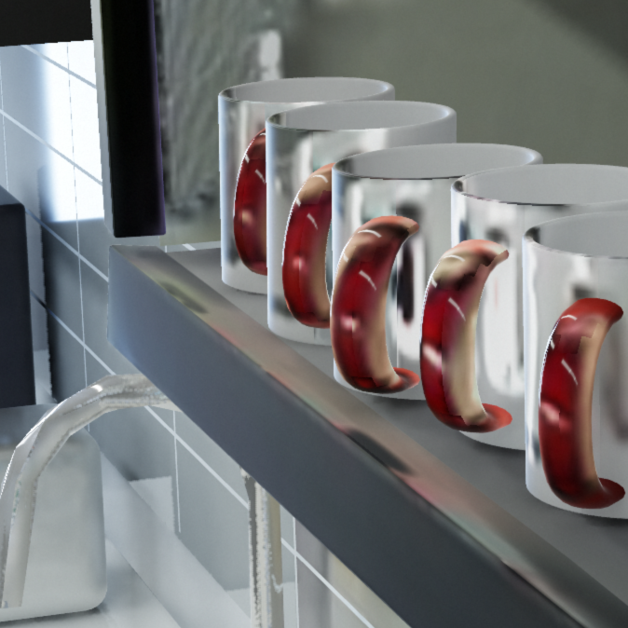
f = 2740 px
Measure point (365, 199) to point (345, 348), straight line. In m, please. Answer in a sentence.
A string stretched from point (365, 199) to point (345, 348) would measure 0.063 m.

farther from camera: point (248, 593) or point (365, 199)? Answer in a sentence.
Of point (248, 593) and point (365, 199), the more remote from the camera is point (248, 593).

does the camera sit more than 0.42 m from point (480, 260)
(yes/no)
Yes

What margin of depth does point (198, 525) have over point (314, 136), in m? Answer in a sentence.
Taking point (314, 136) as the reference, point (198, 525) is farther away by 1.494 m.

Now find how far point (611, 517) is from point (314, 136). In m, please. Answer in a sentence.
Measured in 3D, the distance from point (314, 136) to point (611, 517) is 0.287 m.

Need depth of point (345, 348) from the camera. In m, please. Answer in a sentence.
The distance from the camera to point (345, 348) is 1.043 m.

